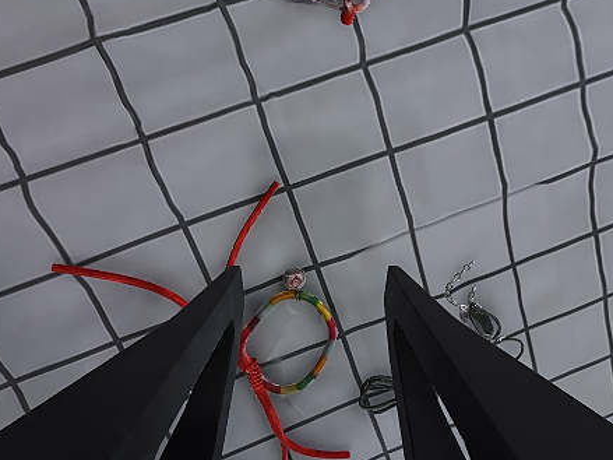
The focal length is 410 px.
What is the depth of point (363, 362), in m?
0.20
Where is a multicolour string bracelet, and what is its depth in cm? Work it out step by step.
Position in the image: (292, 283)
Opposite edges: (255, 386), (319, 299)
Apparent span = sqrt((319 - 255)^2 + (386 - 299)^2) = 108 px
Physical span: about 5.1 cm
Distance = focal length * physical span / apparent span = 410 * 5.1 / 108 = 19.4 cm
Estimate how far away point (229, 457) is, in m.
0.20
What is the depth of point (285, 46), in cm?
15.5
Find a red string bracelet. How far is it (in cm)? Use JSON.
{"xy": [302, 449], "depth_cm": 20.2}
